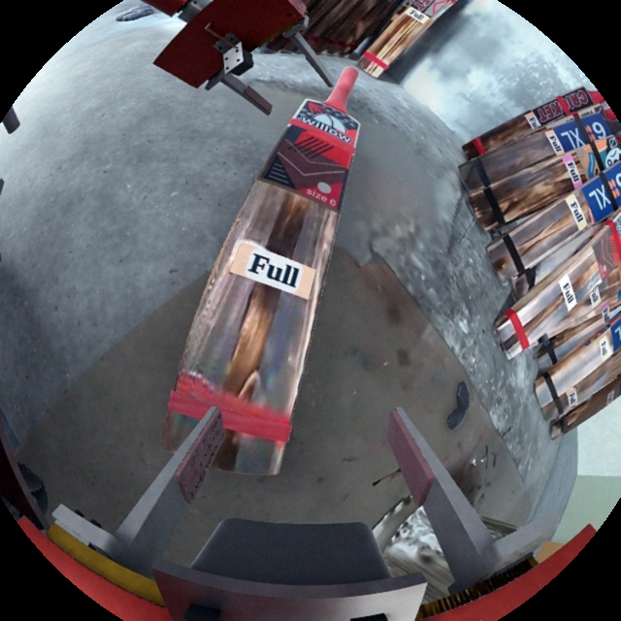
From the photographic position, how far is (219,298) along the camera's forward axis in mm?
217

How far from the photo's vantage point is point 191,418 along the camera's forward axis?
184 mm

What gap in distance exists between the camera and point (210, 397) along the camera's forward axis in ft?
0.636

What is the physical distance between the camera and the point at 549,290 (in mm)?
371

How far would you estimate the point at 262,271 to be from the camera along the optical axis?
23.5 centimetres

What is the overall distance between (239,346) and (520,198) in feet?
2.392

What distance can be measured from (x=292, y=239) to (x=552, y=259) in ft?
2.290

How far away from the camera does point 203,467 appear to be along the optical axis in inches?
3.62

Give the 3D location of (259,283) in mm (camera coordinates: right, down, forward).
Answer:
(-48, -25, 232)

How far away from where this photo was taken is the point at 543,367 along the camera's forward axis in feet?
1.752

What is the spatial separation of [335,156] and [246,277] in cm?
23.0

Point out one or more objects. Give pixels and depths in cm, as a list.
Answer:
- cricket bat (257, 275): 23.3 cm
- leaning bat (551, 185): 37.0 cm

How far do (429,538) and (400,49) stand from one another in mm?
1255

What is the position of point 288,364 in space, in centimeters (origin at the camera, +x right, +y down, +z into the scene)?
(-2.0, 5.0, 22.6)

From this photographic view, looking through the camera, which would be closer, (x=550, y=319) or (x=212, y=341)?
(x=212, y=341)

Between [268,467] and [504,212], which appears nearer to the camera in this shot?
[268,467]

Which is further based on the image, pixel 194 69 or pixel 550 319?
pixel 550 319

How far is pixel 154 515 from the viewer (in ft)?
0.167
